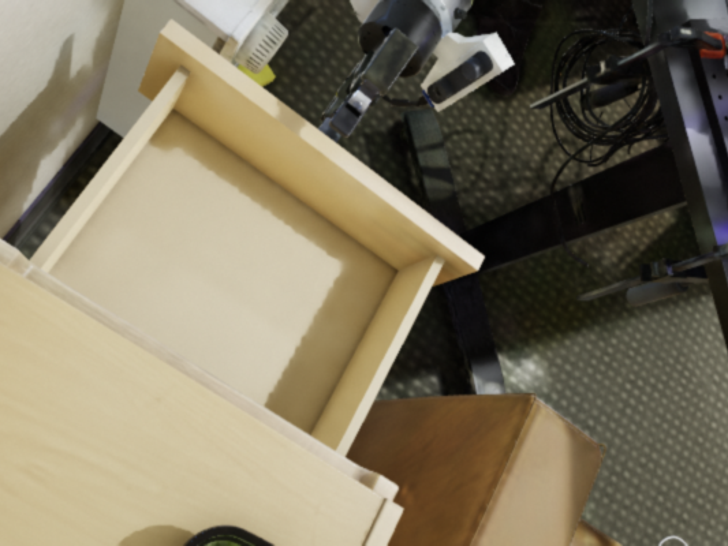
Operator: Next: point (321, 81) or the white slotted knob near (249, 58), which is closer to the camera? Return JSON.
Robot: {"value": "white slotted knob near (249, 58)"}
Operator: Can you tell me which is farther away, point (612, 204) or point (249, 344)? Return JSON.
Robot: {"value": "point (612, 204)"}
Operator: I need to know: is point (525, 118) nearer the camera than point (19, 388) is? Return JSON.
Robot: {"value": false}
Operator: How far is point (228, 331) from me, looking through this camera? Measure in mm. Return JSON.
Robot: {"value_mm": 784}
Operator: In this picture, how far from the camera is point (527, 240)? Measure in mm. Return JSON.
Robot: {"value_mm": 1245}
